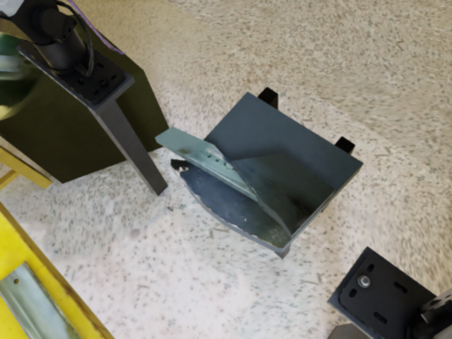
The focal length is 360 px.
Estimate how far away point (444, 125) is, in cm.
107.9
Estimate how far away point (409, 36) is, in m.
1.23
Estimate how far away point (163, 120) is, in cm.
101.7
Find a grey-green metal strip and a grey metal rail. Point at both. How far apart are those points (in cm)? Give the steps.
Grey-green metal strip: pixel (224, 170), depth ≈ 61.0 cm
Grey metal rail: pixel (31, 318), depth ≈ 42.6 cm
Offset in the image plane ≈ 28.4 cm
Depth offset = 61.0 - 42.6 = 18.4 cm
Total distance = sqrt(offset in the image plane^2 + depth offset^2) = sqrt(28.4^2 + 18.4^2) = 33.8 cm
